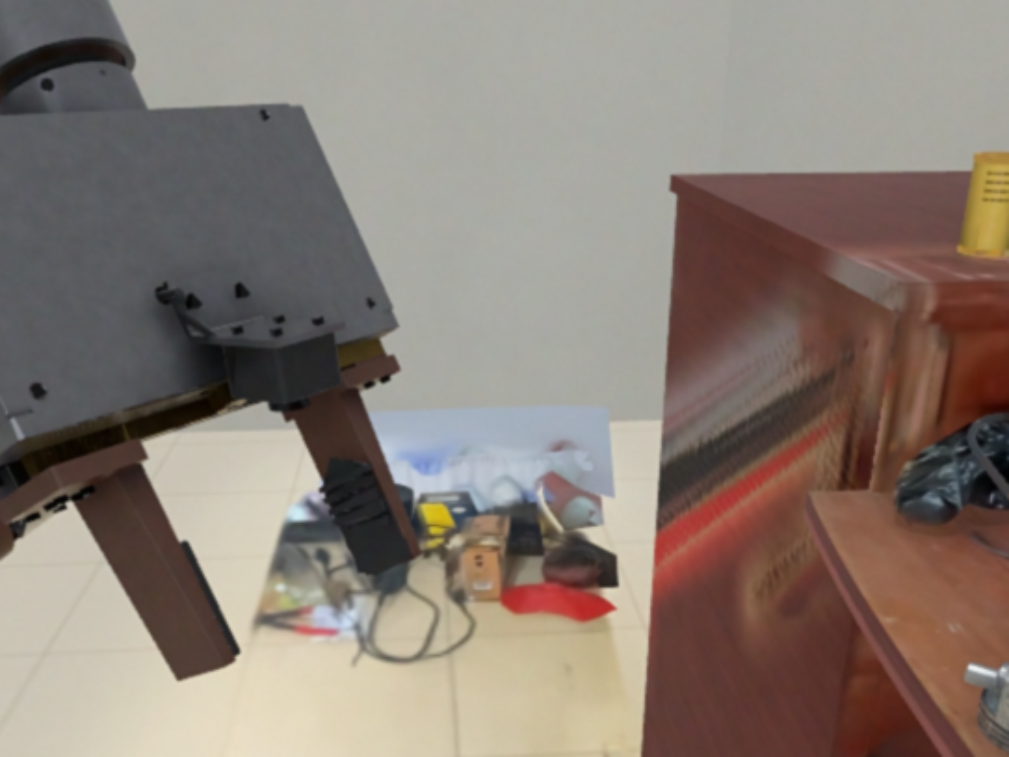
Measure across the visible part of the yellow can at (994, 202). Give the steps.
Physical size ≈ 7.1 cm
Endpoints: (985, 256), (1004, 152)
Apparent size = sqrt((1004 - 985)^2 + (256 - 152)^2) = 106 px
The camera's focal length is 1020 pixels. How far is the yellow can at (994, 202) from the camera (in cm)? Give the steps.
Depth = focal length * physical size / apparent size = 1020 * 7.1 / 106 = 68.3 cm
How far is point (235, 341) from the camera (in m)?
0.280
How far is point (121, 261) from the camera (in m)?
0.282
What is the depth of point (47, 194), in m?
0.271
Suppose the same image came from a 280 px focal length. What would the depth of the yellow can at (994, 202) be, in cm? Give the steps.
Depth = focal length * physical size / apparent size = 280 * 7.1 / 106 = 18.8 cm
